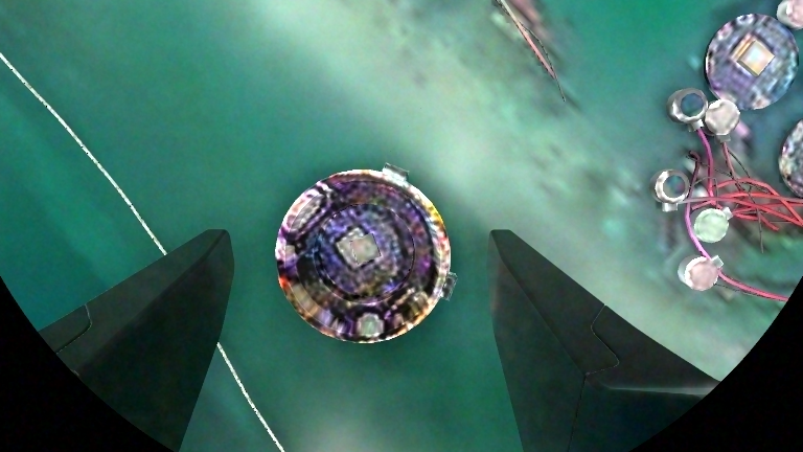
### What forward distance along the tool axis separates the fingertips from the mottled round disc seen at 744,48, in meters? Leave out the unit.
0.031

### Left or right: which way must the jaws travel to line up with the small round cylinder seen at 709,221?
right

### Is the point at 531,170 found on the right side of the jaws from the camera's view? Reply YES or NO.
YES.

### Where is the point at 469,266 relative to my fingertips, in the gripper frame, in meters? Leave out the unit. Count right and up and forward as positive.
(0.025, -0.012, 0.011)

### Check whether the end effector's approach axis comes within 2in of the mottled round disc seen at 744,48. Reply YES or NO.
NO.

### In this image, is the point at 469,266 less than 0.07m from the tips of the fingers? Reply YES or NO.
YES.

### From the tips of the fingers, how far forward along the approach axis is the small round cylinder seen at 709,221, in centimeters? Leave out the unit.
1.2

